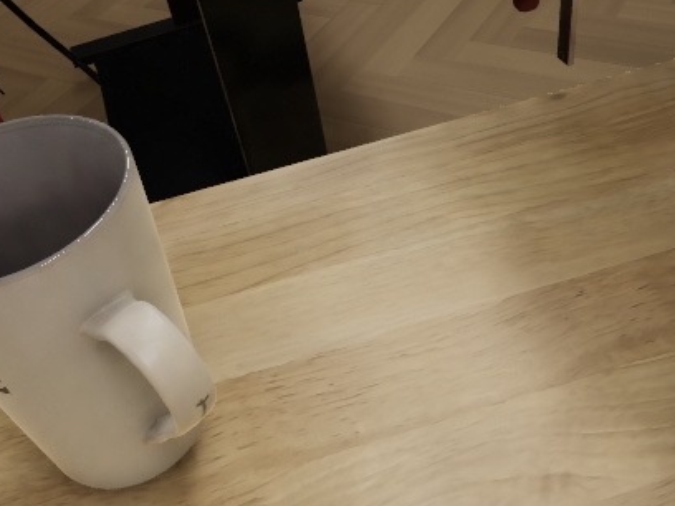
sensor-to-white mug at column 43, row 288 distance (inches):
8.7
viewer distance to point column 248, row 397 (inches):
13.1
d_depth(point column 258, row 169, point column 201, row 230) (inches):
13.3
